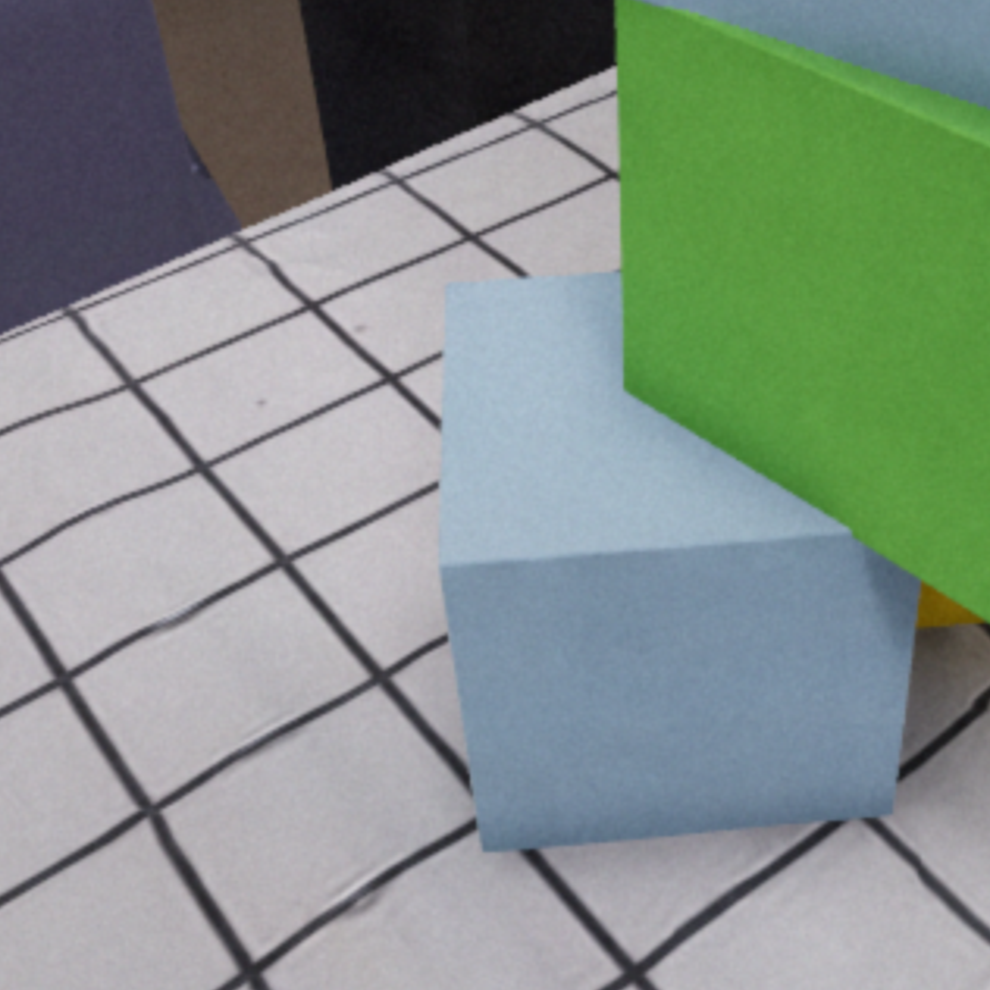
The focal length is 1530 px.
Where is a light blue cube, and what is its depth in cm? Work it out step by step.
Pixel: (603, 546)
Edge pixels: (438, 571), (851, 533)
Span in the image = √((851 - 438)² + (571 - 533)²) = 415 px
Real span ≈ 5.9 cm
Depth = focal length × real span / span in the image = 1530 × 5.9 / 415 = 21.8 cm
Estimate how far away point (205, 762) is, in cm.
27.0
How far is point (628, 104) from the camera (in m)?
0.209
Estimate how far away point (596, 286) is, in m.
0.266
